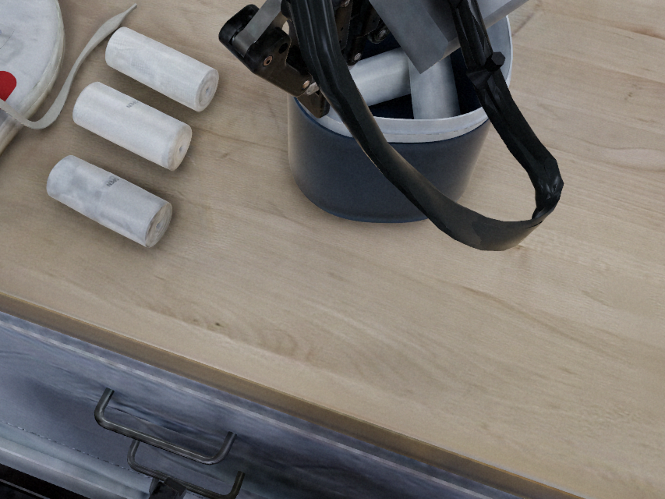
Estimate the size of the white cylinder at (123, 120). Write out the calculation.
Real span ≈ 8.4 cm
Endpoints: (77, 98), (187, 151)
Span in the image = sqrt((187 - 77)^2 + (151 - 98)^2) = 122 px
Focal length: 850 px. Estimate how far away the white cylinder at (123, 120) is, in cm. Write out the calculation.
Distance from the camera = focal length * real span / span in the image = 850 * 8.4 / 122 = 58.5 cm
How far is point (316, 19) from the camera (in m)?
0.179
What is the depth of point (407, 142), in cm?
49.1
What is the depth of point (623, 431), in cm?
50.6
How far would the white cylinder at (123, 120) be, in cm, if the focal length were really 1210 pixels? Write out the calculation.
Distance from the camera = focal length * real span / span in the image = 1210 * 8.4 / 122 = 83.3 cm
